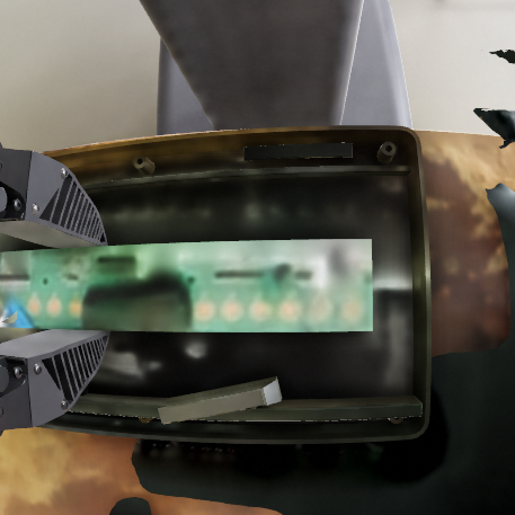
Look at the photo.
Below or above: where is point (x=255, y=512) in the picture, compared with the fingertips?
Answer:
below
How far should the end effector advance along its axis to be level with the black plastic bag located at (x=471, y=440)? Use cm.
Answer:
~1.0 centimetres
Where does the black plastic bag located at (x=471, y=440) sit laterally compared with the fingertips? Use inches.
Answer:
right: 6.9 inches
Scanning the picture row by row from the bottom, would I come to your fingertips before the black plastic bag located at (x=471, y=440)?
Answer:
no
